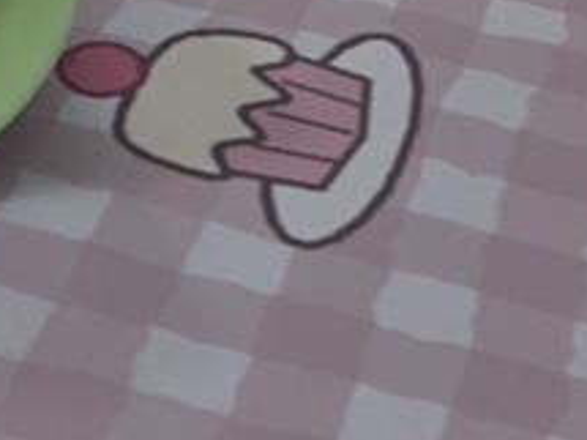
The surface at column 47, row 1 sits 11.9 inches from the camera.
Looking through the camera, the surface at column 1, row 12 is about 12.4 inches away.
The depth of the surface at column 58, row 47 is 11.8 inches.
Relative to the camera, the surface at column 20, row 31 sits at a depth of 12.1 inches.
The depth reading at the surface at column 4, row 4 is 12.4 inches.
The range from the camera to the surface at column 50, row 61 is 11.8 inches.
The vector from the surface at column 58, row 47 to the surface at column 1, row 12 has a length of 0.8 inches.
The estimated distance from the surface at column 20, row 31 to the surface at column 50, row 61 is 0.4 inches.
